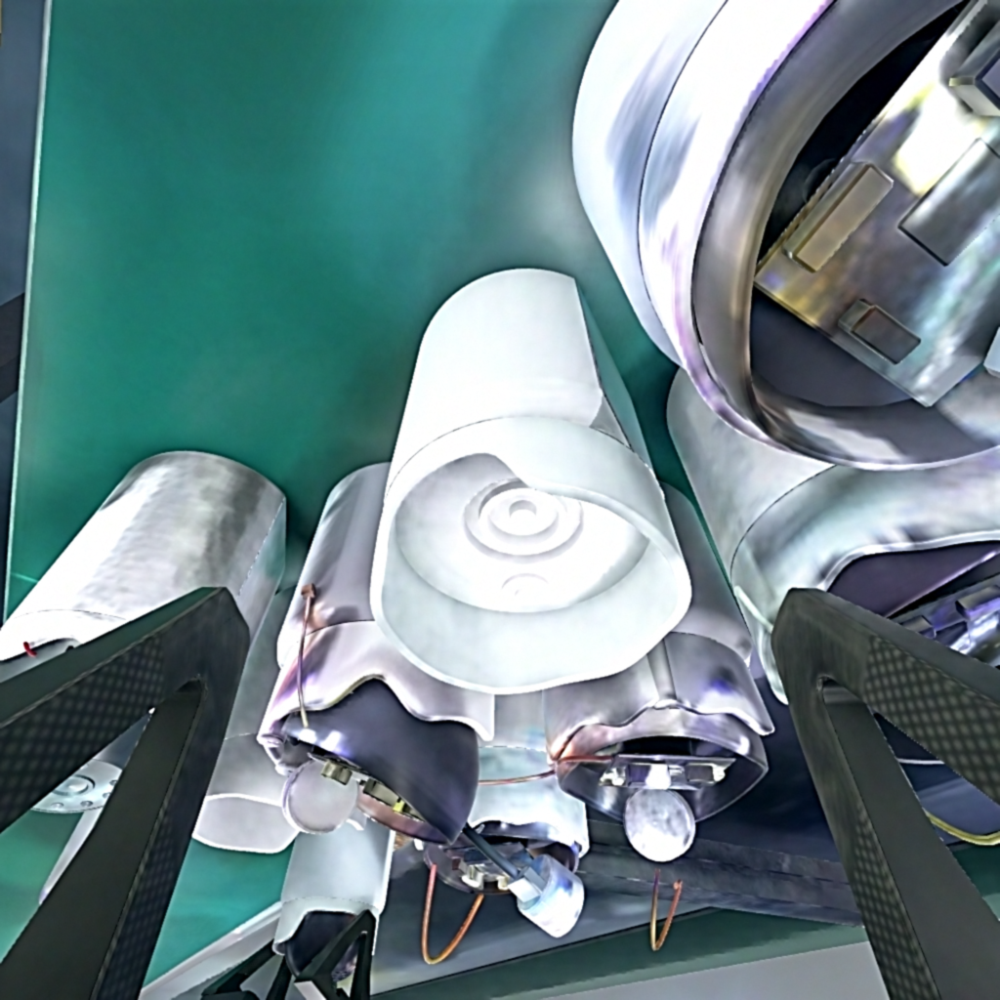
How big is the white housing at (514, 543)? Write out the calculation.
Real span ≈ 13.5 cm
Edge pixels: (441, 307), (558, 684)
Span in the image = √((558 − 441)² + (684 − 307)²) = 395 px
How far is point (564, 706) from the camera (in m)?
0.196
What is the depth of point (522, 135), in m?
0.173
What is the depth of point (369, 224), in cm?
19.1
